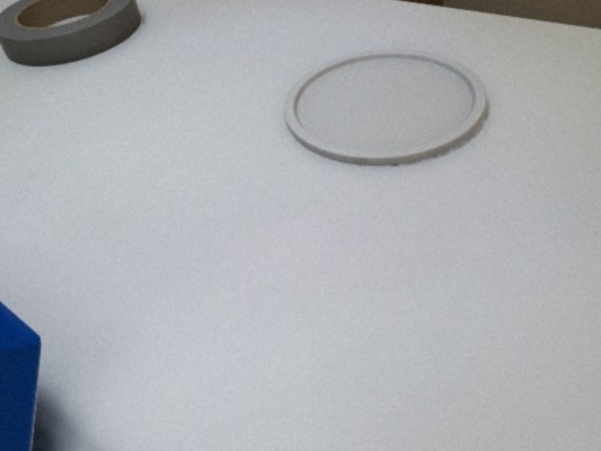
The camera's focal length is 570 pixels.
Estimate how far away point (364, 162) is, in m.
0.253
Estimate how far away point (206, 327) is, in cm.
19.9
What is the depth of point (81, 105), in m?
0.325
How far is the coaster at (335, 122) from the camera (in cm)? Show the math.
Actual span ≈ 9.8 cm
Edge pixels: (284, 107), (485, 107)
Span in pixels = 485 − 284 = 201 px
Distance = focal length × actual span ÷ span in pixels = 570 × 9.8 ÷ 201 = 27.8 cm
